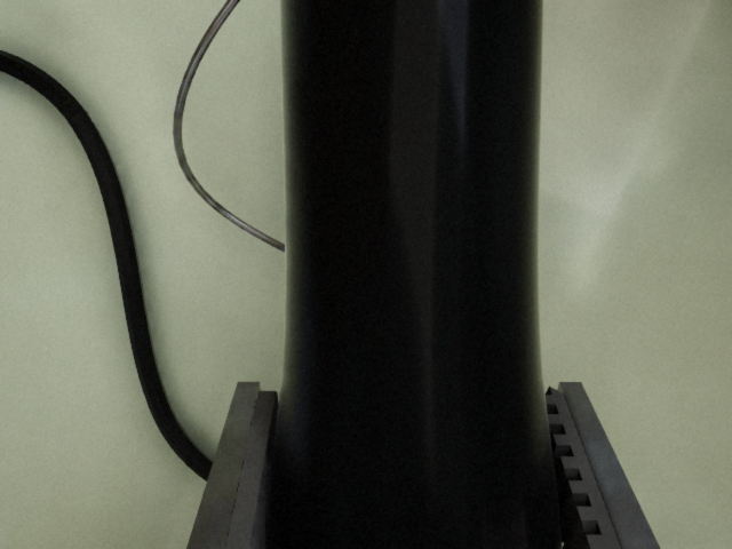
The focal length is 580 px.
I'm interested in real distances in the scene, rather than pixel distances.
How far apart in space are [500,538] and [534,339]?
1.00 inches

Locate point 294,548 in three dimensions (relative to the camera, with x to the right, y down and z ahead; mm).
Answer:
(-9, 36, 77)

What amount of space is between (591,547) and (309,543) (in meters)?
0.035

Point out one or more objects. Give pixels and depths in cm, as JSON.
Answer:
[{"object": "black cord", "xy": [108, 176], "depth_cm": 14.4}]

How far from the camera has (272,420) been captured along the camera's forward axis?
9.1 cm

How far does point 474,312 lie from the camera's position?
0.070 m

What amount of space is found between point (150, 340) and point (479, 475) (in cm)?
10.8

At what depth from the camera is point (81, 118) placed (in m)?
0.143

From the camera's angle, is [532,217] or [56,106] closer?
[532,217]

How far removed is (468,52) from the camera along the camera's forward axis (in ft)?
0.219

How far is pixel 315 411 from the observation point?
7.5cm

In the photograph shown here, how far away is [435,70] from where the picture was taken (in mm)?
66

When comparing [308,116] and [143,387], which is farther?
[143,387]

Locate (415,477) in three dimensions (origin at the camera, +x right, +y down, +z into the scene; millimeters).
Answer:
(6, 24, 70)

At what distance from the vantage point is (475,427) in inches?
2.79

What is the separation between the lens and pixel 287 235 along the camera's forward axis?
0.264 ft
